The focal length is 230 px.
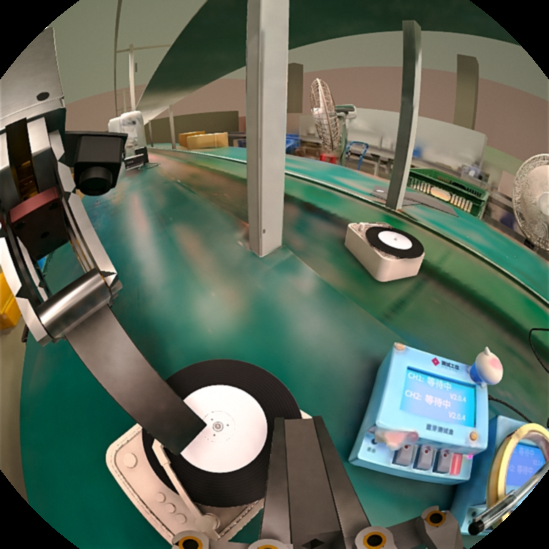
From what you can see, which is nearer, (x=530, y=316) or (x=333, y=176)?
(x=530, y=316)

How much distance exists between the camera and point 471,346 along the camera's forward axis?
0.733 feet

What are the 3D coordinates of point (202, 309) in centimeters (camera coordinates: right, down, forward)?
(-8.6, 4.2, 26.8)

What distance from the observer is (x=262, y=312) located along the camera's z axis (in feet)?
0.87

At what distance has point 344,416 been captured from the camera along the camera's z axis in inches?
6.49

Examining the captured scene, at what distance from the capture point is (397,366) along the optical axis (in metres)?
0.15

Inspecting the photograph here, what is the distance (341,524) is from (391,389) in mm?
121

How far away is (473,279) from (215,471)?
1.644 ft

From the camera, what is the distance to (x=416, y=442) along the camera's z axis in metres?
0.11

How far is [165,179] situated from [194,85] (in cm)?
99.9

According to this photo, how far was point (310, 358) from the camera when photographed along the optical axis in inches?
8.46

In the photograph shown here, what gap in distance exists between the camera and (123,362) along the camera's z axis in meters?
0.07

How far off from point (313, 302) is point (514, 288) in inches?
18.95

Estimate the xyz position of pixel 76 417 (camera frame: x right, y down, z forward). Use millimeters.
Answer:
(-194, 140, 137)

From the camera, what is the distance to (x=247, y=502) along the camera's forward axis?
80 mm

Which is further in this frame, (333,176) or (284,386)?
(333,176)

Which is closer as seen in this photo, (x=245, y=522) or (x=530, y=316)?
(x=245, y=522)
